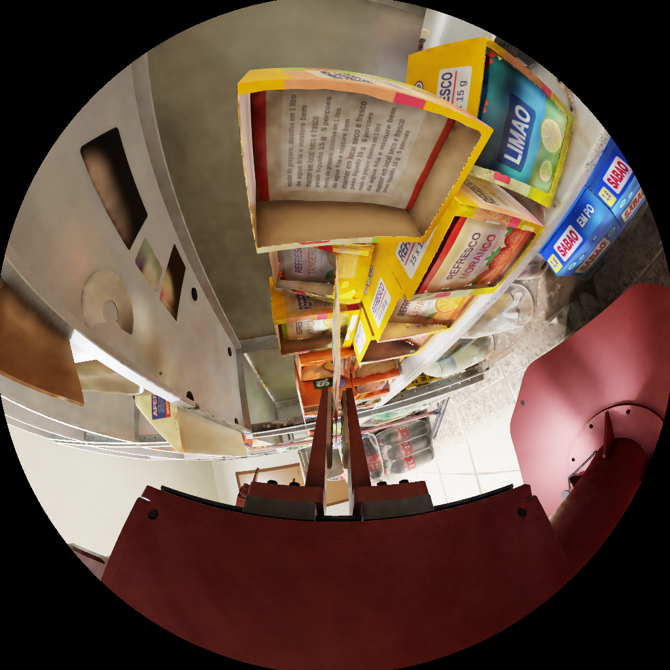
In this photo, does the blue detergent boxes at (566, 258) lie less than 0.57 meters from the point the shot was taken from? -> yes
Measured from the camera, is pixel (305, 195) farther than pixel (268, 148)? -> yes
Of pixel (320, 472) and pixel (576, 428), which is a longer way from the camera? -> pixel (576, 428)
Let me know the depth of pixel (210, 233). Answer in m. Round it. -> 0.38
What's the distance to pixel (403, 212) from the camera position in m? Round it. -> 0.16
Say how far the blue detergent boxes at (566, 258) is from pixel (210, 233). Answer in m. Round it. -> 0.68
